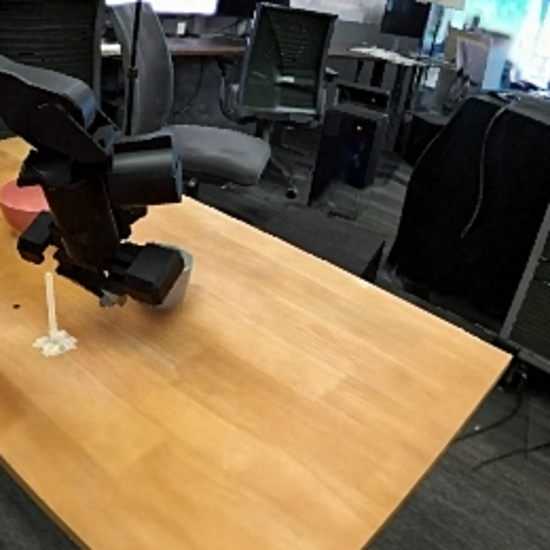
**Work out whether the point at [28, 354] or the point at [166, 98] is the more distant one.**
point at [166, 98]

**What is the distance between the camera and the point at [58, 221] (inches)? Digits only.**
21.0

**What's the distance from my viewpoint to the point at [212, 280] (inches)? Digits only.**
33.2

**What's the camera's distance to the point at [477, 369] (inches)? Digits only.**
29.3

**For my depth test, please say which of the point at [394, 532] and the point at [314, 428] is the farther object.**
point at [394, 532]

